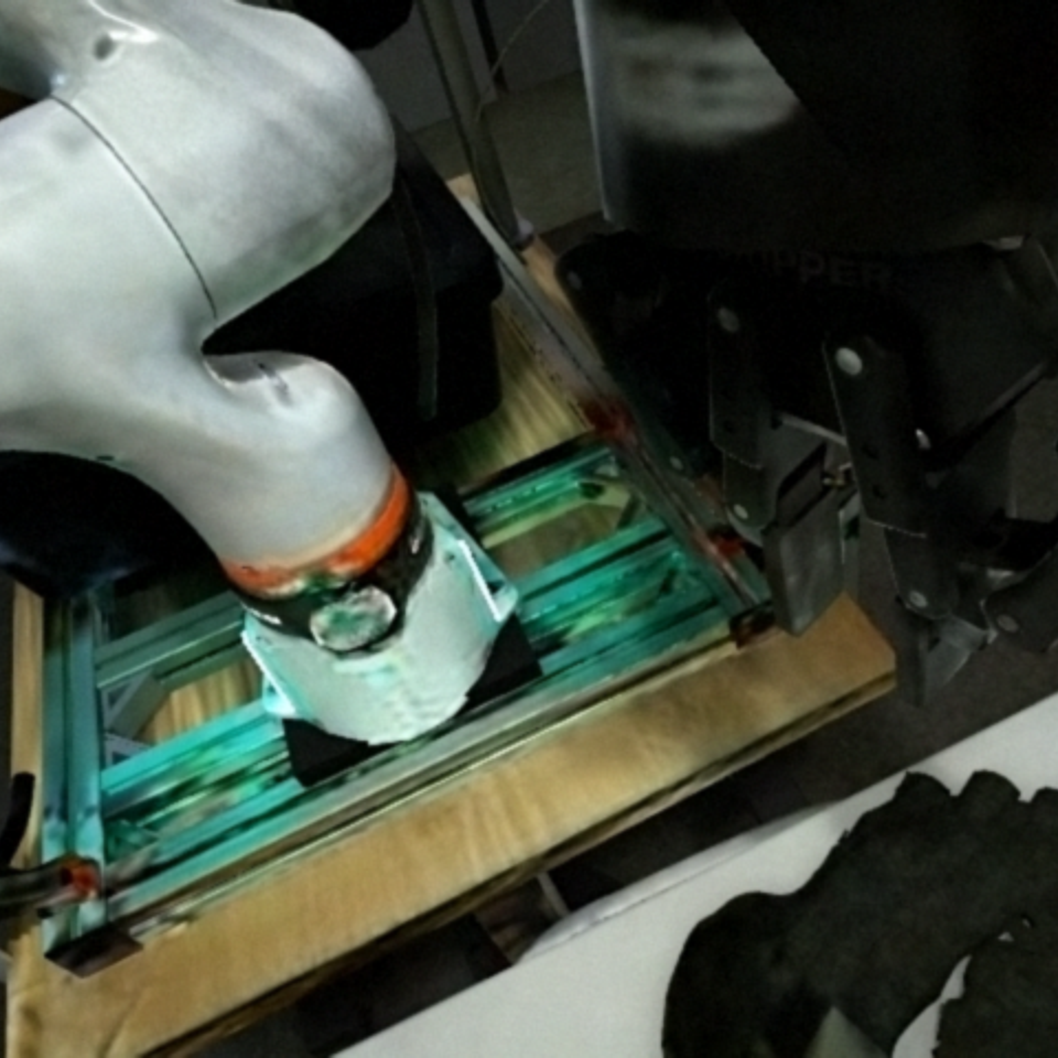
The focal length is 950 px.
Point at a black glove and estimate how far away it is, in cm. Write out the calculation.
Location: (891, 966)
Edge pixels: (844, 832), (949, 978)
Apparent span = √((949 − 844)² + (978 − 832)²) = 180 px
True span ≈ 7.2 cm
Depth = focal length × true span / apparent span = 950 × 7.2 / 180 = 38.0 cm
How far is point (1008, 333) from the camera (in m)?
0.133
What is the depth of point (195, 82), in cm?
38.1
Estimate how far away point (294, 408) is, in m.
0.468
